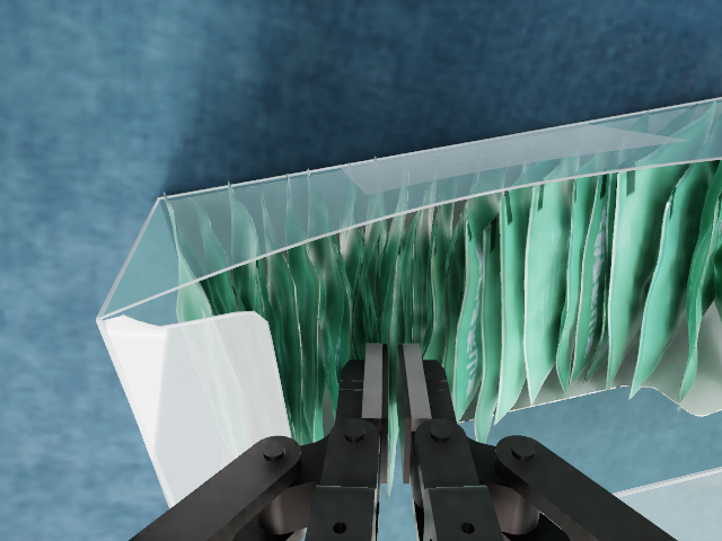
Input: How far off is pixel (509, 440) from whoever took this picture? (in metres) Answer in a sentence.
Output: I'd estimate 0.130 metres.
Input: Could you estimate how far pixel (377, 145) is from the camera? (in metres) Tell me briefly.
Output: Approximately 0.218 metres.
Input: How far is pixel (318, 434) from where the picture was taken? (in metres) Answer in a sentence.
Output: I'd say 0.174 metres.
